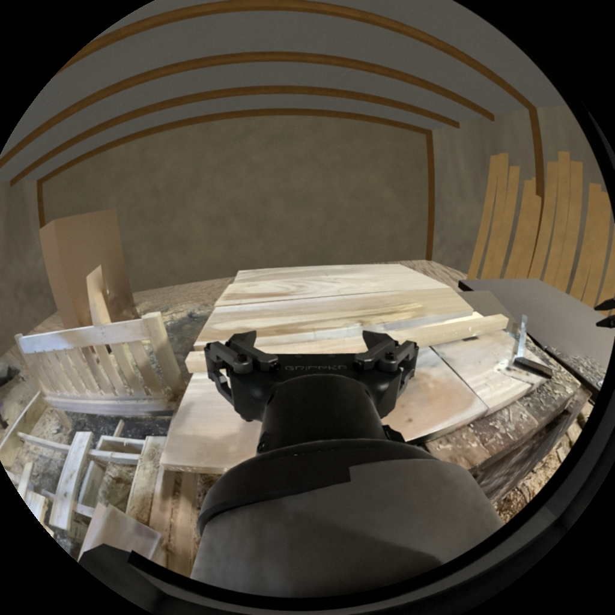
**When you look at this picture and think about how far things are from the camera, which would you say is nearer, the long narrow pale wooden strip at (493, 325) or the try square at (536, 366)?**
try square

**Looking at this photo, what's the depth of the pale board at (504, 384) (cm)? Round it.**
33

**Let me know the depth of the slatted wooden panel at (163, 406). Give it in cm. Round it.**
98

